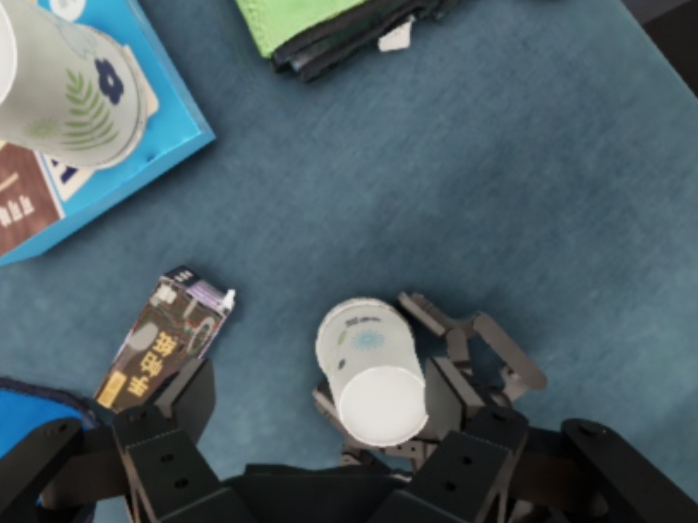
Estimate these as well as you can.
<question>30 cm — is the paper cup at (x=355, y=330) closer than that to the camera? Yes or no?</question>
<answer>yes</answer>
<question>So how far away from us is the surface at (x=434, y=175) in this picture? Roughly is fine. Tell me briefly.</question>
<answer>Maybe 28 cm.</answer>
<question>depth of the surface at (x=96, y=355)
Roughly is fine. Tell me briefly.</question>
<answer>Close to 27 cm.</answer>
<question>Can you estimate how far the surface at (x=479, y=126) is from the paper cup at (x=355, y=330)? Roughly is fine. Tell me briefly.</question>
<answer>Estimated: 16 cm.</answer>
